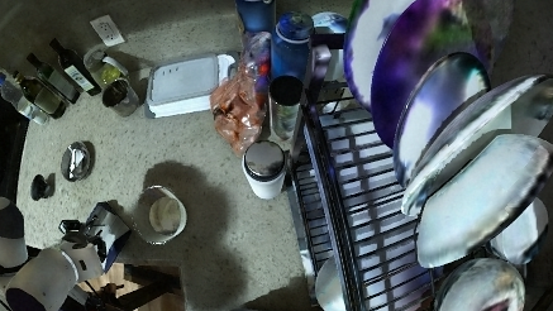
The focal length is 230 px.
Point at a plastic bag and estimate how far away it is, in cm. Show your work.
Pixel: (233, 109)
Endpoints: (231, 146), (248, 31)
Span in the image = √((248 − 231)² + (146 − 31)²) = 116 px
Physical span ≈ 28.6 cm
Distance from the camera = focal length × physical span ÷ span in the image = 230 × 28.6 ÷ 116 = 56.7 cm
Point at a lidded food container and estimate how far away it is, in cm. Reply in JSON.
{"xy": [166, 79], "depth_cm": 65.8}
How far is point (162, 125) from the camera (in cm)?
60.9
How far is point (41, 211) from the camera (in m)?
0.492
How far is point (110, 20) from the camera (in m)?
0.465
